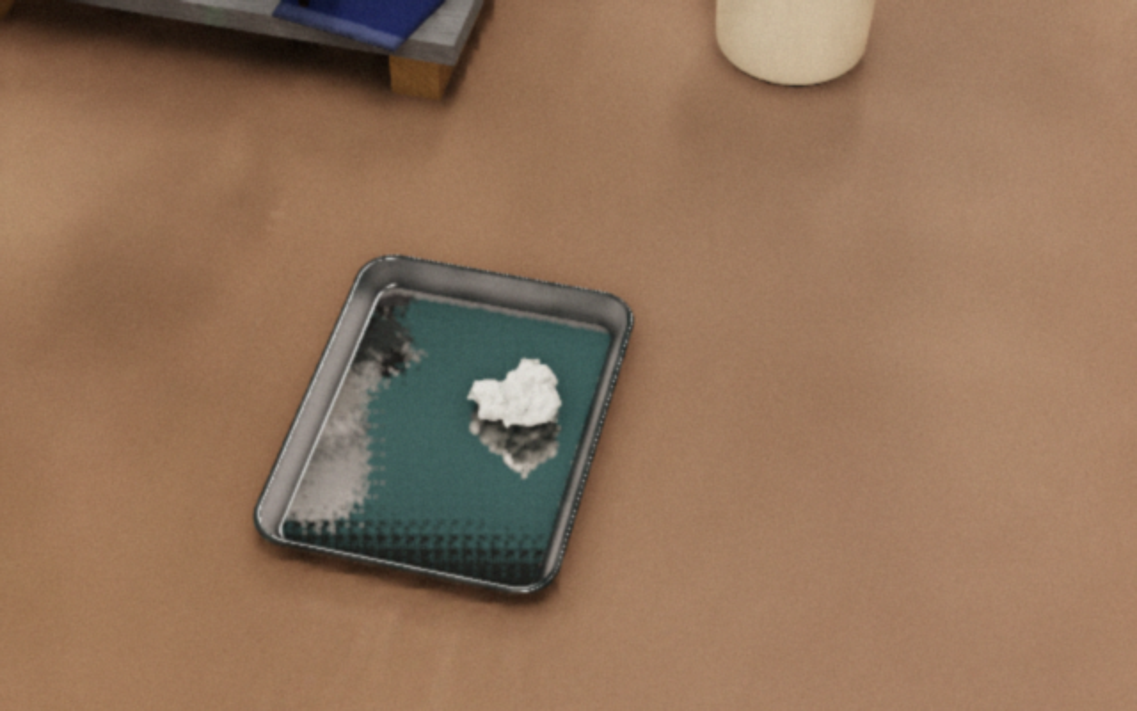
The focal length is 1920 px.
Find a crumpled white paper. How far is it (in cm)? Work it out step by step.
Pixel: (532, 406)
Endpoints: (478, 417), (557, 380)
Span in pixels = sqrt((557 - 478)^2 + (417 - 380)^2) = 87 px
Real span ≈ 6.0 cm
Depth = focal length * real span / span in pixels = 1920 * 6.0 / 87 = 132.4 cm
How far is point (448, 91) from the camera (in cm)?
153.1
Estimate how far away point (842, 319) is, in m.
1.37
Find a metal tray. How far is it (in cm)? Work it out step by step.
Pixel: (398, 356)
Endpoints: (311, 379), (591, 464)
Span in pixels = sqrt((591 - 311)^2 + (464 - 379)^2) = 293 px
Real span ≈ 20.3 cm
Depth = focal length * real span / span in pixels = 1920 * 20.3 / 293 = 133.0 cm
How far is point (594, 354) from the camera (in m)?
1.35
